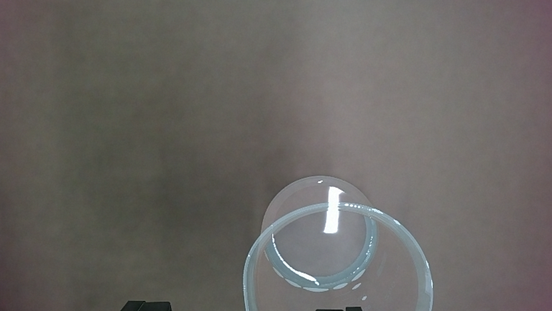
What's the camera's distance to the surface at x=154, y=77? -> The camera is 293 mm from the surface at x=154, y=77.
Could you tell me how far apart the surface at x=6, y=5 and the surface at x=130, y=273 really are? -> They're about 172 mm apart.
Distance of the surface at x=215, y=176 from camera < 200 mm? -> No.
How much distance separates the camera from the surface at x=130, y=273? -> 306 mm, roughly.
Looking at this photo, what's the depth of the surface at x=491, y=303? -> About 305 mm.
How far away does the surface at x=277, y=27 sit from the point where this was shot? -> That's 289 mm.
